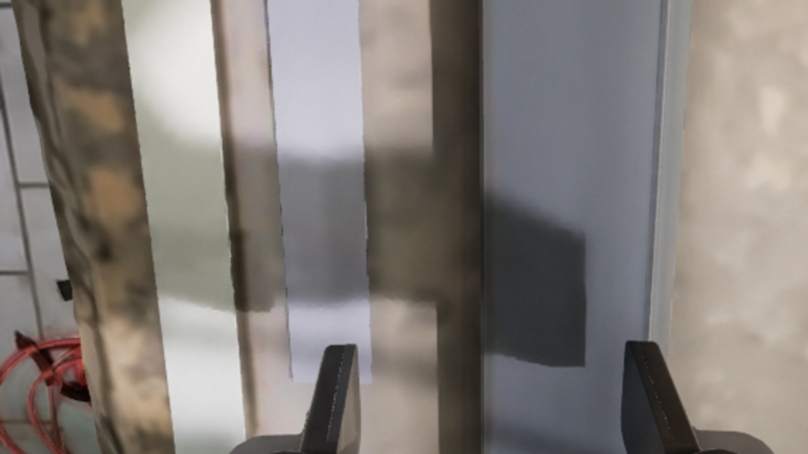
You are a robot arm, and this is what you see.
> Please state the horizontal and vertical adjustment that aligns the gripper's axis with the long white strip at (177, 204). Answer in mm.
Left: 72 mm, up: 23 mm
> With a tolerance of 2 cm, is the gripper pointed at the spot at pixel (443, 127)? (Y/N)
N
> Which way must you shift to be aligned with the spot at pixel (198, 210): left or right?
Left
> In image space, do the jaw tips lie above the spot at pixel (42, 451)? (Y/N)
Y
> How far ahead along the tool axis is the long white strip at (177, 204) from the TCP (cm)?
4 cm
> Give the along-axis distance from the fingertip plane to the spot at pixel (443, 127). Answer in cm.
4 cm
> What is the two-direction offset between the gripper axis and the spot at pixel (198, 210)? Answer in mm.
Left: 67 mm, up: 22 mm
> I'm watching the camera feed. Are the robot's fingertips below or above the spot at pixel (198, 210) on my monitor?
Below
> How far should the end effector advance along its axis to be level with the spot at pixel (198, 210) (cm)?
4 cm
